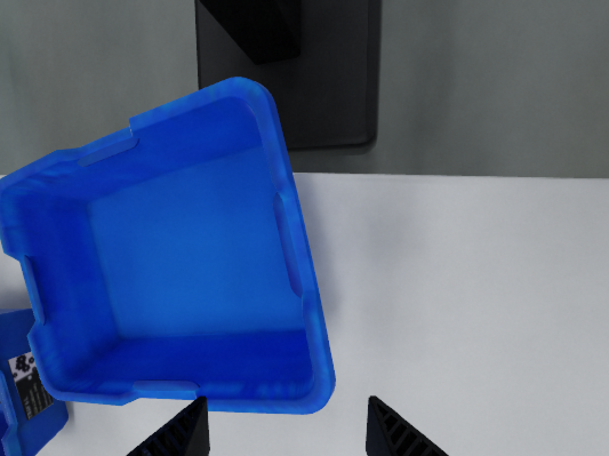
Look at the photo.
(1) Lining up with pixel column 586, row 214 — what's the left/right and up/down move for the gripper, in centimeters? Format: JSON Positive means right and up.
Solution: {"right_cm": 21.0, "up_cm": 7.6}
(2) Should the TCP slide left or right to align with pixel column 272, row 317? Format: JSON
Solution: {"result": "left"}
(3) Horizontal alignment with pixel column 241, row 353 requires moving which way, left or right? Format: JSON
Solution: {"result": "left"}
